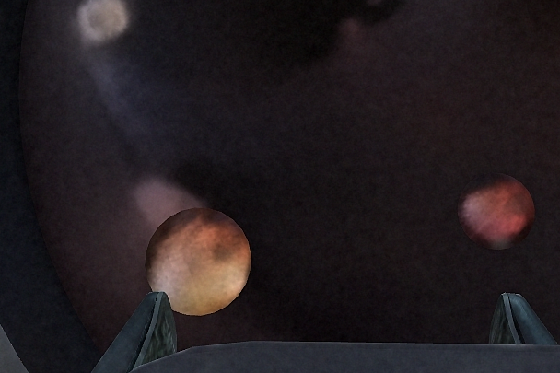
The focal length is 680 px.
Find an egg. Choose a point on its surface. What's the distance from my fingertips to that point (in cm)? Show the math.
Where the fingertips would meet: pixel (329, 319), depth ≈ 12.6 cm
Egg: pixel (190, 275), depth ≈ 20.3 cm
Forward = object depth - fingertip depth = 20.3 - 12.6 = 7.7 cm
Right of the fingertips ≈ -4.1 cm
Down from the fingertips ≈ 0.6 cm
Straight-line distance = √(forward² + right² + down²) = √(7.7² + (-4.1)² + 0.6²) = 8.7 cm
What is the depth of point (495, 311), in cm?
12.6
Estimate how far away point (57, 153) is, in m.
0.216
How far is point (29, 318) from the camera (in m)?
0.180
